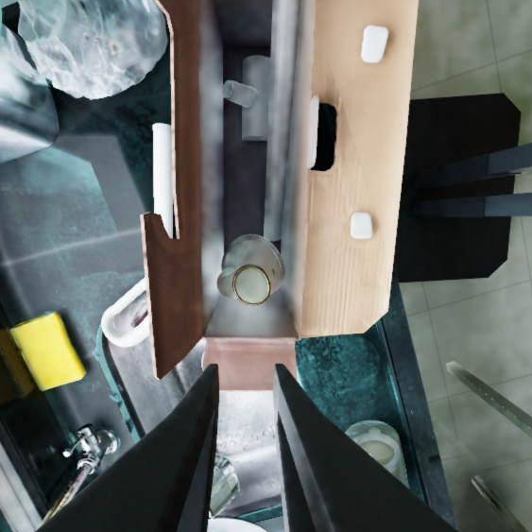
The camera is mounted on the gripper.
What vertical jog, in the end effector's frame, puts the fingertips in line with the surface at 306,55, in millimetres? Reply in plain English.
The TCP, moving up or down in the end effector's frame to center on the surface at 306,55, needs to go 128 millimetres up.

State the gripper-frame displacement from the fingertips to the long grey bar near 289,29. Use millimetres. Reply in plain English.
41 millimetres to the right, 156 millimetres up and 286 millimetres forward in the gripper frame.

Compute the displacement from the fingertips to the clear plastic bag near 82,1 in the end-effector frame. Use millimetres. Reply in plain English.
Shift 159 millimetres to the left, 184 millimetres up and 315 millimetres forward.

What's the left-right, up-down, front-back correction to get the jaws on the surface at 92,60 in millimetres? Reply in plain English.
166 millimetres to the left, 138 millimetres up and 329 millimetres forward from the fingertips.

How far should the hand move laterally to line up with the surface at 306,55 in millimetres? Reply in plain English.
About 50 millimetres to the right.

